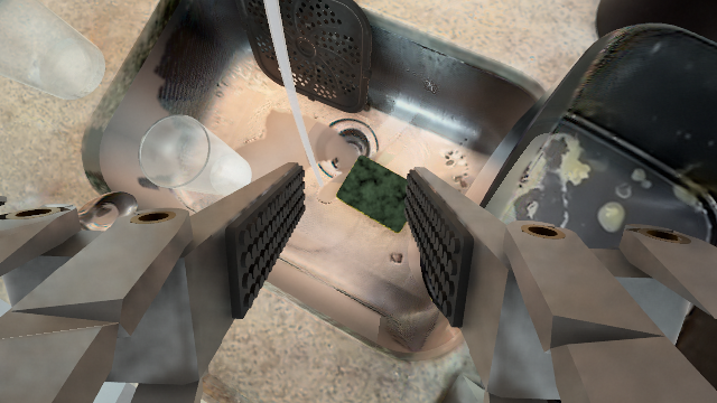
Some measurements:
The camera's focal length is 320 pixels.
> Which of these is nearer to the robot's fingertips: the black perforated tray at (351,12) or the translucent cup at (176,166)?
the black perforated tray
> To get the tool pointing straight at point (314,48), which way do I go and by how much?
left: 58 mm, up: 106 mm
> Forward distance along the tool axis, fingertips to point (384,144)?
about 350 mm
> What's the approach distance from the fingertips to point (314,48)?
about 313 mm
> What distance along the pointing axis separates the jaws from point (118,155)?
about 249 mm
> How far do I shift left or right to line up with point (118,155)?
left: 286 mm
> The gripper needs to line up with point (384,144); what side-to-side move does that take?
right: 36 mm
